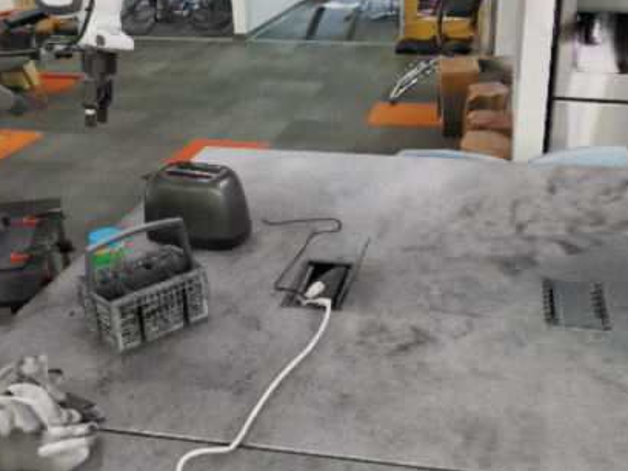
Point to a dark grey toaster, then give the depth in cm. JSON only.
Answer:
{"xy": [222, 214], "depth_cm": 190.7}

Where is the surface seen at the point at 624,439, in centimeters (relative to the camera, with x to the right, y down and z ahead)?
(50.9, 33.5, 125.1)

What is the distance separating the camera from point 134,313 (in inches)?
60.45

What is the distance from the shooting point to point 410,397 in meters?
1.378

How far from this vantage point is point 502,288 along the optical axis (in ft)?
5.630

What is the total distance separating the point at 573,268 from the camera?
1787 mm

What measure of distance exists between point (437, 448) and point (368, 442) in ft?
0.373

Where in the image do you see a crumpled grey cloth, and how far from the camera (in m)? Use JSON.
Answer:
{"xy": [40, 427], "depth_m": 1.228}

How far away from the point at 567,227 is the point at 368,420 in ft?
3.093

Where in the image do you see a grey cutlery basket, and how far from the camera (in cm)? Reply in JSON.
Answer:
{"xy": [130, 299], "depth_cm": 151.3}

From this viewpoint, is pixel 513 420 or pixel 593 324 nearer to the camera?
pixel 513 420

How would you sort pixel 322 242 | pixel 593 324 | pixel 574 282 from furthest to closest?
pixel 322 242
pixel 574 282
pixel 593 324

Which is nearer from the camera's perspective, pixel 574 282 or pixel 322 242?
pixel 574 282

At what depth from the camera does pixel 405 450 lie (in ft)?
4.120

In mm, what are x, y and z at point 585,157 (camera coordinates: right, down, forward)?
(984, -281, 2731)

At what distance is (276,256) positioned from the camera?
1.909 meters

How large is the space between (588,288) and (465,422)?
561mm

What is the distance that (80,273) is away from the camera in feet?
6.137

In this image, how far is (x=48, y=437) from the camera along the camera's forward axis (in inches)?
48.99

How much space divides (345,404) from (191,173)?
829mm
